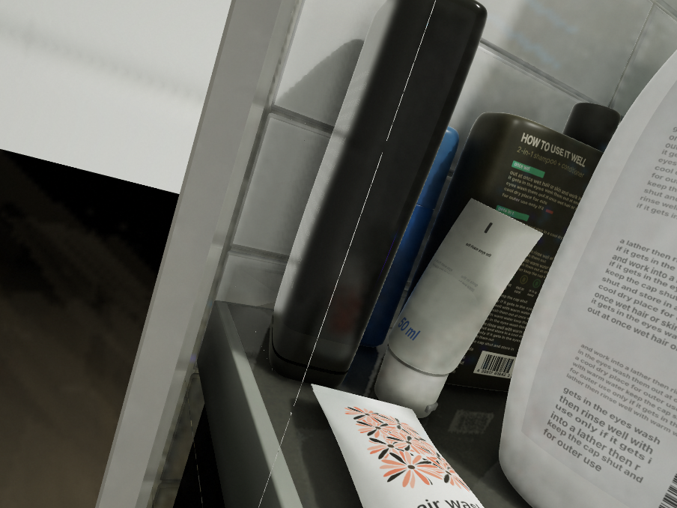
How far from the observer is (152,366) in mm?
264

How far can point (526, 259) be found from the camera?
22.8cm

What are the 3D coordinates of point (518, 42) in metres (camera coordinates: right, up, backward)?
(0.106, 0.124, -0.265)

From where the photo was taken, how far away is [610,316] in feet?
0.50

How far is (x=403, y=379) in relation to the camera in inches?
7.66

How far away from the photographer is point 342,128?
196 mm

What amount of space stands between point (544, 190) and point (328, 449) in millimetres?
154

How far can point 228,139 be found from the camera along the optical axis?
238 millimetres

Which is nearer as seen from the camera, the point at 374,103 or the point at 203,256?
the point at 374,103

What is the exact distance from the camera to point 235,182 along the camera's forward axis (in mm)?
235

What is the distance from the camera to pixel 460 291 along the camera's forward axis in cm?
18.9

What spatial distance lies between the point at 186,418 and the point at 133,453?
0.04 metres

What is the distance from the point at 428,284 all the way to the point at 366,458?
9.0 centimetres

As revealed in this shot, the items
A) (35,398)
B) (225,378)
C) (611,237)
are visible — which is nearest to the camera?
(611,237)

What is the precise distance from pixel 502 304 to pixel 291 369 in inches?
4.39

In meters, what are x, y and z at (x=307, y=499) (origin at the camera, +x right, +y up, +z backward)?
(-0.009, -0.071, -0.136)

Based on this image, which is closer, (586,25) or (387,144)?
(387,144)
